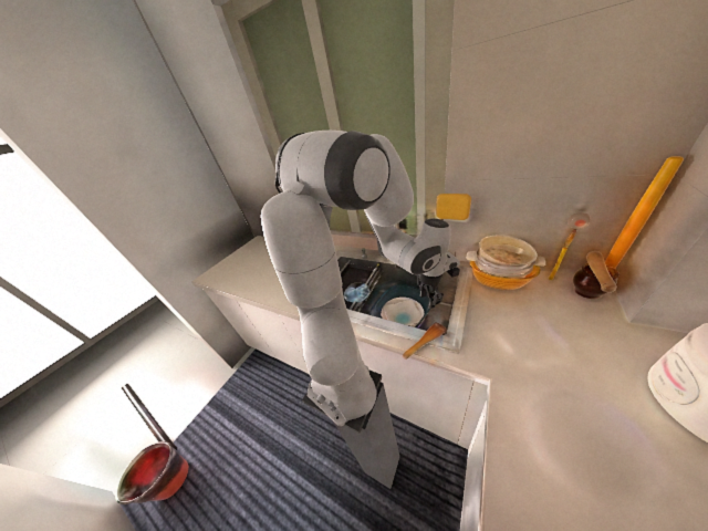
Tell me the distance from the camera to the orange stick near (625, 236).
74.0 cm
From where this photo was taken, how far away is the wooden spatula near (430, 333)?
82.1 cm
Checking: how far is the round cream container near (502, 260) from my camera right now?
92.3 cm
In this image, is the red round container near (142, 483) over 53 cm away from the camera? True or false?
true
